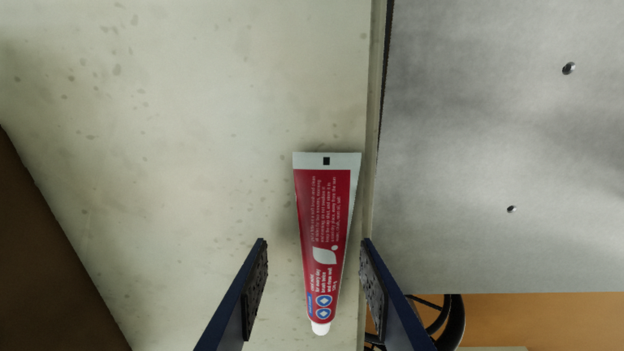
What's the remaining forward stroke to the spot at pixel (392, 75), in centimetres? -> 13.3 cm
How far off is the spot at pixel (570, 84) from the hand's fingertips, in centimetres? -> 33.6 cm
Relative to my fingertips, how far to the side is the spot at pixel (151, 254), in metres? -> Left: 0.118 m
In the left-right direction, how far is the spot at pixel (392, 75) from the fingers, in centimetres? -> Right: 8.5 cm
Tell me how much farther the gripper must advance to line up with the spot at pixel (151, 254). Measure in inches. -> 0.7 in
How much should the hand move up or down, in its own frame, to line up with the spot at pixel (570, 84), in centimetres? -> Up: 12.7 cm
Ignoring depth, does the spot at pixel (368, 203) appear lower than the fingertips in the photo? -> No
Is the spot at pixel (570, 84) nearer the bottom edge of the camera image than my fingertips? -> No
